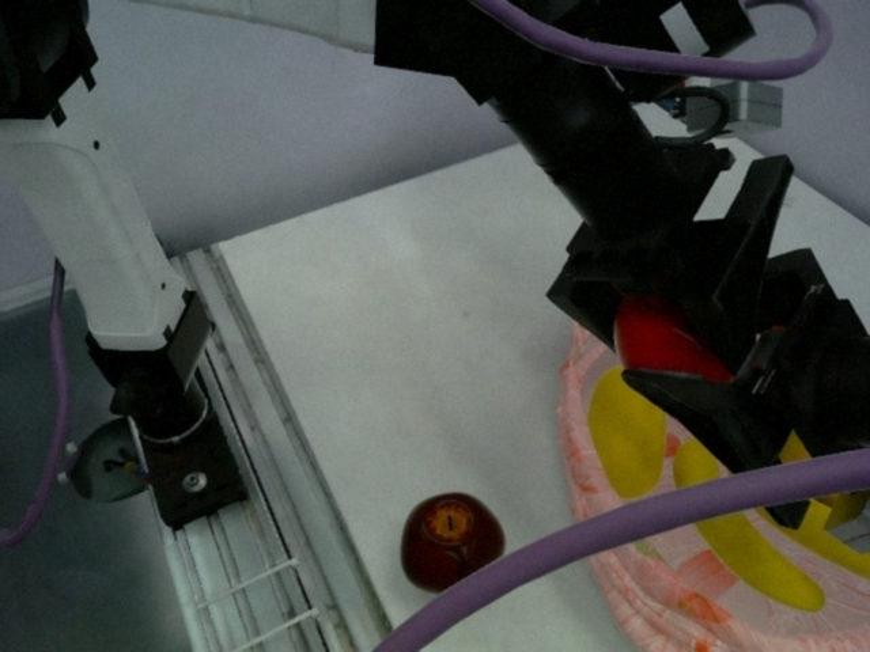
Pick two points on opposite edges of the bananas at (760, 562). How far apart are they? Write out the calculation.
Real span ≈ 3.5 cm
Opposite edges: (742, 581), (774, 548)
Span in the image = √((774 - 742)² + (581 - 548)²) = 46 px
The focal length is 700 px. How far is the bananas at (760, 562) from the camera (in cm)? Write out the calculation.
Depth = focal length · real span / span in the image = 700 · 3.5 / 46 = 53.3 cm
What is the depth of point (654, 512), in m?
0.14
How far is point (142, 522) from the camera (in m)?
0.60
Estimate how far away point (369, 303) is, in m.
0.77
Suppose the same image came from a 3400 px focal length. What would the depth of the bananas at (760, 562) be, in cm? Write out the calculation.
Depth = focal length · real span / span in the image = 3400 · 3.5 / 46 = 258.7 cm
